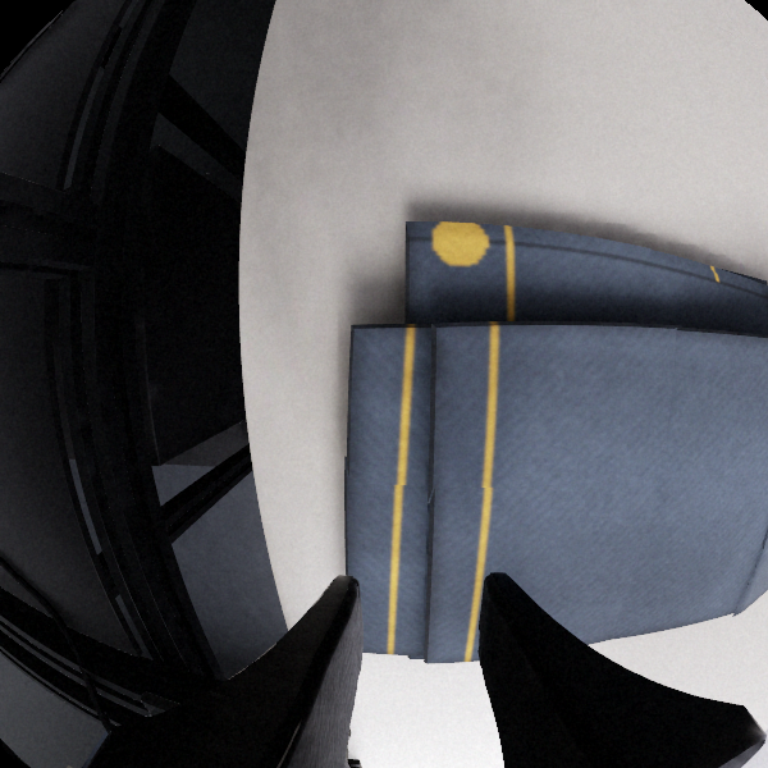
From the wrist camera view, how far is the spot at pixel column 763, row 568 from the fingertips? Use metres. Approximately 0.162 metres.
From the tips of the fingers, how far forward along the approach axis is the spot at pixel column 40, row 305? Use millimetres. 37 millimetres from the fingertips.
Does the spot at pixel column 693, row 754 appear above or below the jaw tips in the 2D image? The spot at pixel column 693, row 754 appears below the jaw tips in the 2D image.
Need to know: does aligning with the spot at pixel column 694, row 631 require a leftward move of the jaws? nope
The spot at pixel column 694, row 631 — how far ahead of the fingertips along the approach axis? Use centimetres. 3.9 centimetres more.
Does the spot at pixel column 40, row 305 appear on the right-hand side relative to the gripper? nope
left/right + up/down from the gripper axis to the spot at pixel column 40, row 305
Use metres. It's 0.179 metres to the left and 0.094 metres up in the gripper's frame.
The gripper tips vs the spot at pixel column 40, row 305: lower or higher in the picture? The gripper tips are lower in the picture.
